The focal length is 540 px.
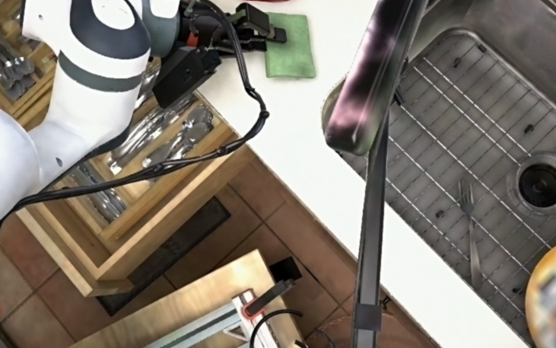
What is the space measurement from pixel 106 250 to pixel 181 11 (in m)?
0.539

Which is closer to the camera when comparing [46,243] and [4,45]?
[46,243]

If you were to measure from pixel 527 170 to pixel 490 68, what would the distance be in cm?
21.1

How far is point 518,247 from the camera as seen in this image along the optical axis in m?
0.993

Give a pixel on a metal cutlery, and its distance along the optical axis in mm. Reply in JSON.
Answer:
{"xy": [163, 151], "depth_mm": 1034}

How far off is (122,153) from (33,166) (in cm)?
59.4

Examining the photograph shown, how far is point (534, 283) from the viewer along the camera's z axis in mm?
964

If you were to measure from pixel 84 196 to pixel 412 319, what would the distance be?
0.670m

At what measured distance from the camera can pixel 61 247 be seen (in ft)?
2.998

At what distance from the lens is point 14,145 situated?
0.424m

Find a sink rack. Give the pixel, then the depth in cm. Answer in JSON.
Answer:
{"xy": [517, 291], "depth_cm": 98.2}

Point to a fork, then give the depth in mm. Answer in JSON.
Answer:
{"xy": [468, 212], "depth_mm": 1004}

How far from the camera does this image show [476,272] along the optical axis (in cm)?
98.5

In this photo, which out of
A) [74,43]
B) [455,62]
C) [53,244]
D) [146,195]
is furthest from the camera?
[455,62]

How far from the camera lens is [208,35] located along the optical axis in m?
0.723

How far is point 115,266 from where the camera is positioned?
0.947m

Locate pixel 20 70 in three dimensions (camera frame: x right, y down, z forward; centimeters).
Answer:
(-49.9, -20.0, 104.7)

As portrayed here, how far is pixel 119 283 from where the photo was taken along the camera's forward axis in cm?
101.3

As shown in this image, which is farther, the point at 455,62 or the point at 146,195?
the point at 455,62

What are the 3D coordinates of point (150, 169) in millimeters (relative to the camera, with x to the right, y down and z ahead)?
(-124, -4, 531)
